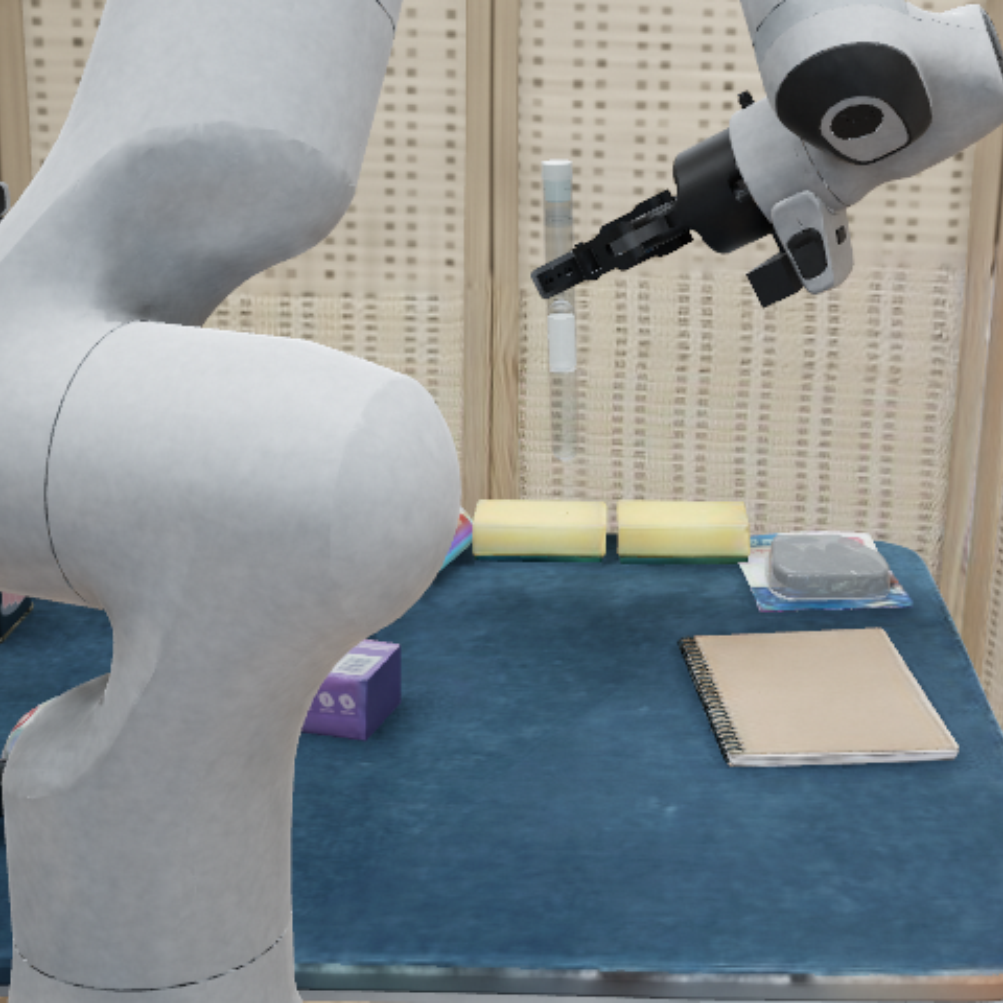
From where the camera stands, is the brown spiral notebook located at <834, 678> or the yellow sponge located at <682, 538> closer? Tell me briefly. That's the brown spiral notebook.
